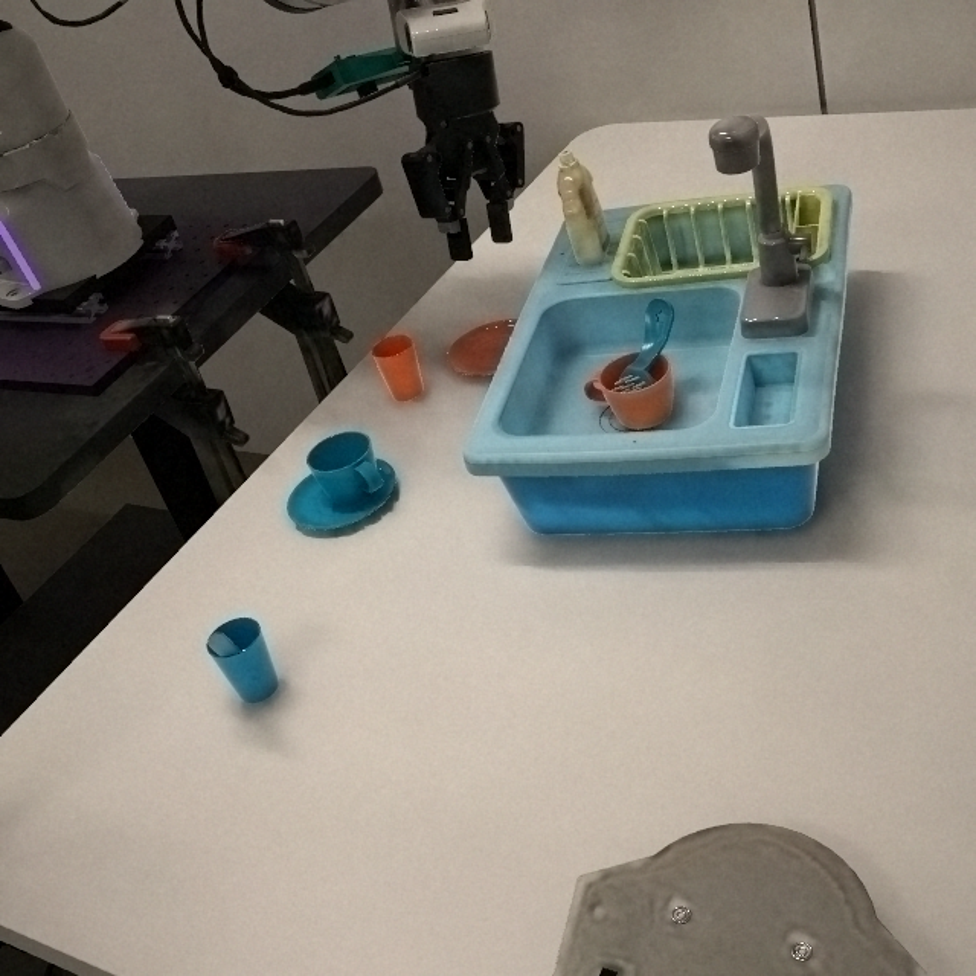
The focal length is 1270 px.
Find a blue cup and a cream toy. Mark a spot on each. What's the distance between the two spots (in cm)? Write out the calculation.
Blue cup: at (246, 633), depth ≈ 94.0 cm
Cream toy: at (592, 250), depth ≈ 111.2 cm
Gap in the image plane ≈ 41.4 cm
Depth gap = 111.2 − 94.0 = 17.2 cm
Total distance = √(gap in the image plane² + depth gap²) = √(41.4² + 17.2²) = 44.8 cm
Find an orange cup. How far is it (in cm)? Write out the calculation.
Position in the image: (389, 362)
Edge pixels: (390, 337), (406, 400)
Span in the image = √((406 − 390)² + (400 − 337)²) = 65 px
Real span ≈ 6.3 cm
Distance from the camera = focal length × real span ÷ span in the image = 1270 × 6.3 ÷ 65 = 123.1 cm
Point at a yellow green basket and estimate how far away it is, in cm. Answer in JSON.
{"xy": [683, 275], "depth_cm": 106.1}
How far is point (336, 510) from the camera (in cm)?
110.0
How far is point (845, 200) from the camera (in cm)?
110.9
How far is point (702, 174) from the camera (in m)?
1.46
